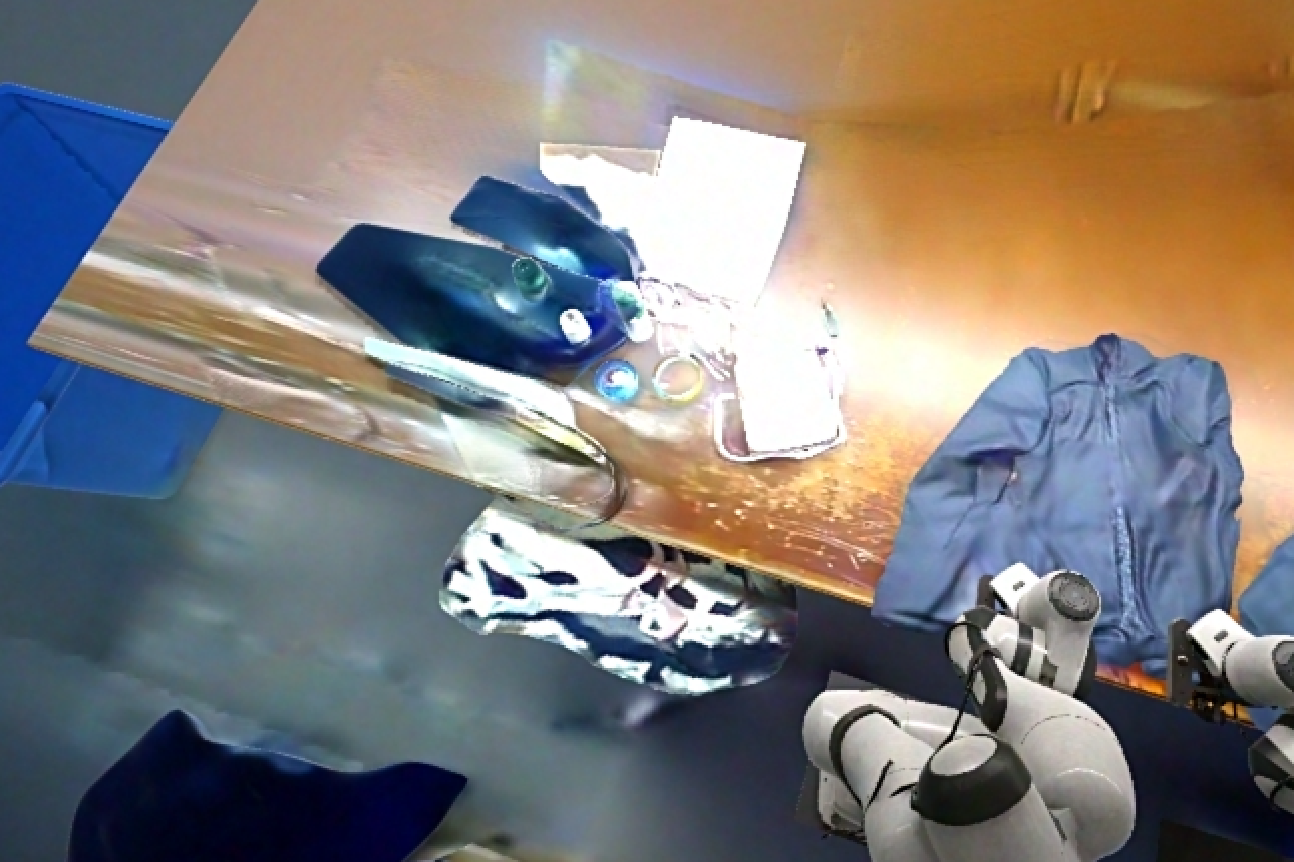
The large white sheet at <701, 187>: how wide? roughly 1.0 ft
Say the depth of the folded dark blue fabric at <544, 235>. roughly 6.0 ft
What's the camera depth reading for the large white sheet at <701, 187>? roughly 6.3 ft
